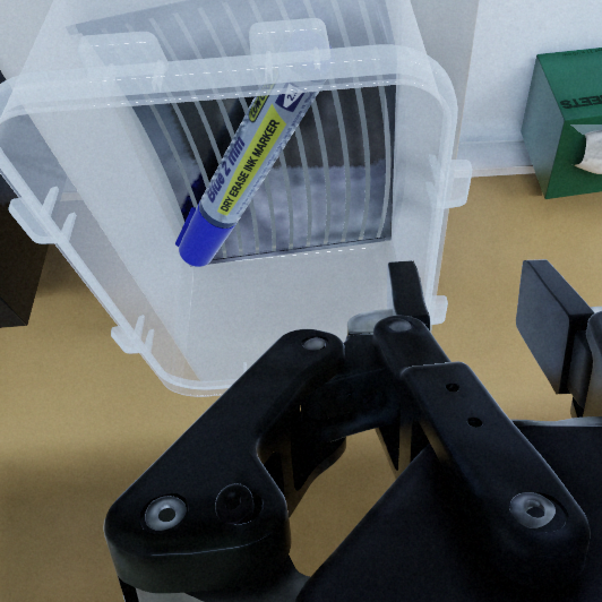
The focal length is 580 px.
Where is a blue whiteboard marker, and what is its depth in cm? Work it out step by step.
Location: (258, 135)
Endpoints: (233, 137), (273, 162)
Apparent size = √((273 - 233)² + (162 - 137)²) = 47 px
Actual size ≈ 1.8 cm
Depth = focal length × actual size / apparent size = 580 × 1.8 / 47 = 22.2 cm
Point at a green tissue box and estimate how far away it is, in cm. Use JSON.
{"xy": [578, 94], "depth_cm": 62.1}
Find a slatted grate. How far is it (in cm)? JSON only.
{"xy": [355, 178], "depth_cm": 26.2}
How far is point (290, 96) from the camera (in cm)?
20.0
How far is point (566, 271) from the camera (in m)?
0.675
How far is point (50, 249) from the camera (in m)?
0.676
